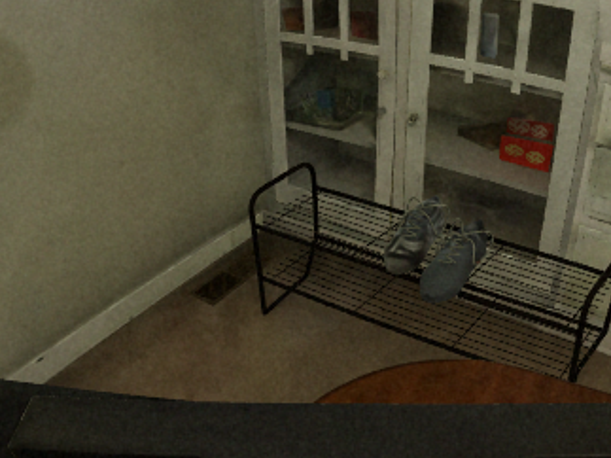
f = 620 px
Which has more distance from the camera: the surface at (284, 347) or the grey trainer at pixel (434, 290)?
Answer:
the surface at (284, 347)
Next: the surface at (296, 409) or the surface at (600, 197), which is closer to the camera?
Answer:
the surface at (296, 409)
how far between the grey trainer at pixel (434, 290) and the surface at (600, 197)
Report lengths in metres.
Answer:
0.52 m
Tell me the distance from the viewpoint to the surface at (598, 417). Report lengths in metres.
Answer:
0.07 m
